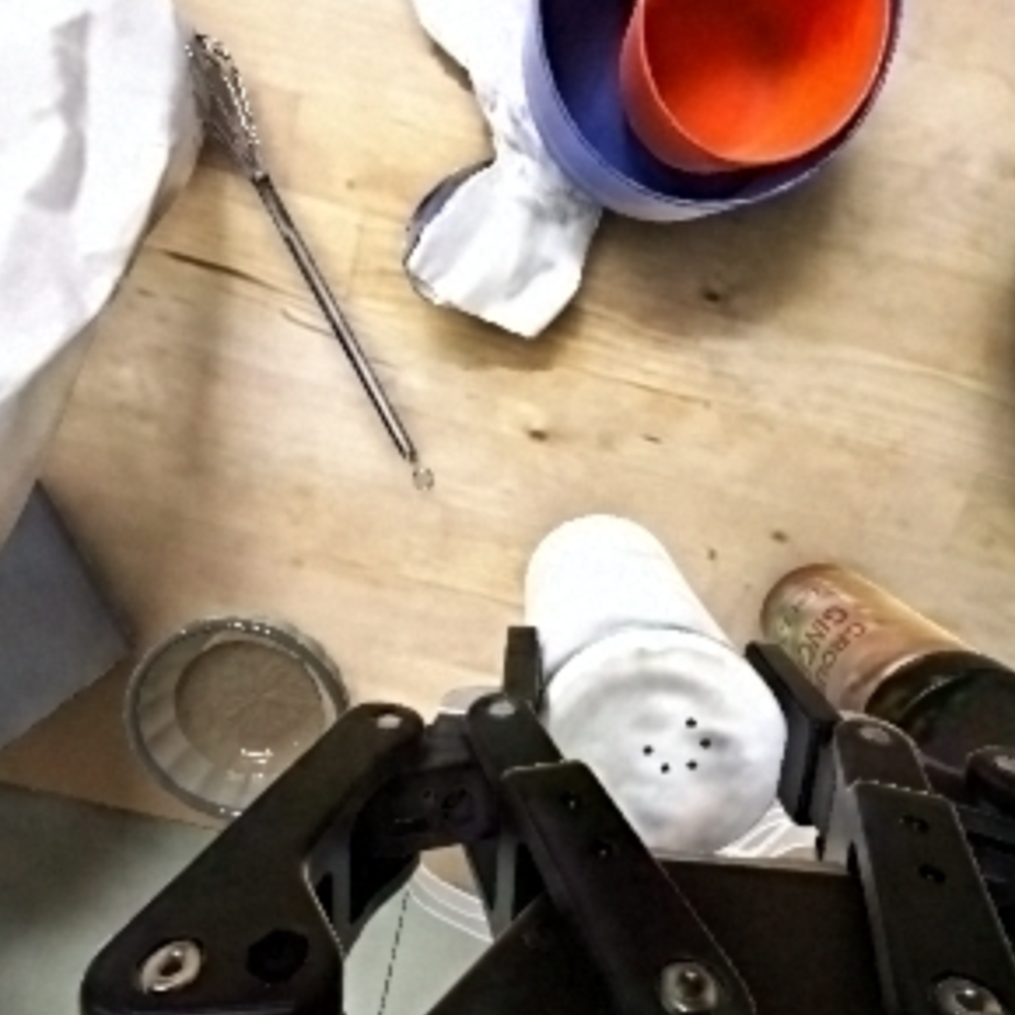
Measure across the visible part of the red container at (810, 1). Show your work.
Physical size ≈ 7.6 cm
Edge pixels: (630, 17), (889, 17)
Size in pixels = 889 - 630 = 259 px
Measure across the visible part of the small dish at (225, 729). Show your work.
Physical size ≈ 8.4 cm
Edge pixels: (150, 774), (300, 630)
Size in pixels = √((300 - 150)² + (774 - 630)²) = 208 px
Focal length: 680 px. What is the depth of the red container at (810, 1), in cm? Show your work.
Depth = focal length · physical size / size in pixels = 680 · 7.6 / 259 = 20.0 cm
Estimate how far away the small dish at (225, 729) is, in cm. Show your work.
Depth = focal length · physical size / size in pixels = 680 · 8.4 / 208 = 27.5 cm
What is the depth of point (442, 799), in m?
0.109
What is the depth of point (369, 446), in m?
0.270
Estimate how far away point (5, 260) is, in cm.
18.4
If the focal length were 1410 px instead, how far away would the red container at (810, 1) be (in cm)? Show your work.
Depth = focal length · physical size / size in pixels = 1410 · 7.6 / 259 = 41.4 cm
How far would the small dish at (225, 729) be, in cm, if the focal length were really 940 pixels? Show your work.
Depth = focal length · physical size / size in pixels = 940 · 8.4 / 208 = 38.0 cm
